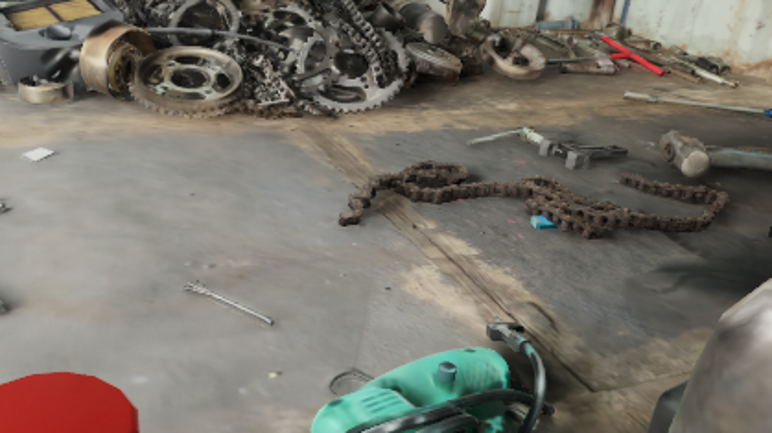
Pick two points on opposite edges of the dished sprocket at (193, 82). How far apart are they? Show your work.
Actual size ~ 18.0 cm
Edges: (127, 82), (251, 82)
Size in the image = 251 - 127 = 124 px
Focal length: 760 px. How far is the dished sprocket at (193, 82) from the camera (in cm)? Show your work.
Depth = focal length * actual size / size in the image = 760 * 18.0 / 124 = 110.3 cm
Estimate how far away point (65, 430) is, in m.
0.15
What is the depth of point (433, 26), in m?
1.32
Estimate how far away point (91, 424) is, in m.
0.15
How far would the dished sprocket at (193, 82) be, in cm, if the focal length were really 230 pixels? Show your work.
Depth = focal length * actual size / size in the image = 230 * 18.0 / 124 = 33.4 cm
